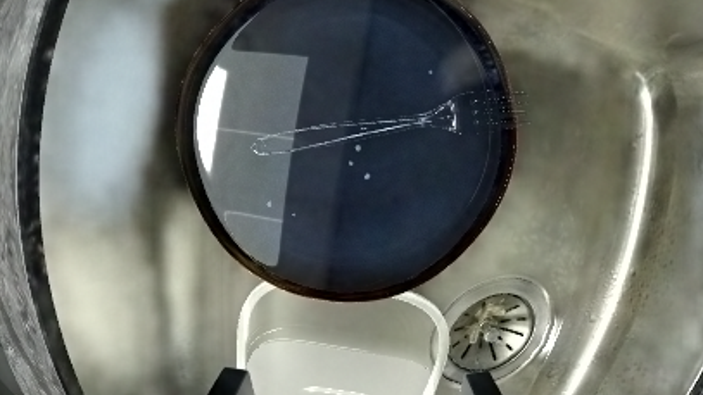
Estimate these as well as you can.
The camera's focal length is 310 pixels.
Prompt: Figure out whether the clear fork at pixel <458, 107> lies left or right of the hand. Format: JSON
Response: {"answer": "right"}

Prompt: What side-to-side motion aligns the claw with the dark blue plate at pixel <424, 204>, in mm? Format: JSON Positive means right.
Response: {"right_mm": 40}

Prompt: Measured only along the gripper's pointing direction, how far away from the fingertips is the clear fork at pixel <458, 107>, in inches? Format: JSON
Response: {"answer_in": 4.1}

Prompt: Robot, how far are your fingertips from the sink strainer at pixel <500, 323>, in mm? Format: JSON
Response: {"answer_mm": 230}

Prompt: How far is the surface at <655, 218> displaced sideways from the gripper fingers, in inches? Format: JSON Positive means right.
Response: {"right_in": 10.2}

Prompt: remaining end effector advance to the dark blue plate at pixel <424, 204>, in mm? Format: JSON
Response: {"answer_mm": 116}

